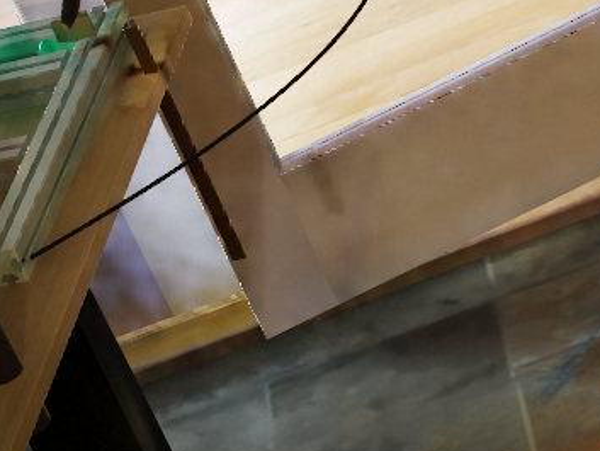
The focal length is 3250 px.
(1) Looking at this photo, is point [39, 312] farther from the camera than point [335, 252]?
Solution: no
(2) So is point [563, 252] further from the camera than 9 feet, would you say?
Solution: yes
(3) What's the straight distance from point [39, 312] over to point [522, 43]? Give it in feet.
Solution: 3.9
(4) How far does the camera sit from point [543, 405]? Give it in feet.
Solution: 12.6
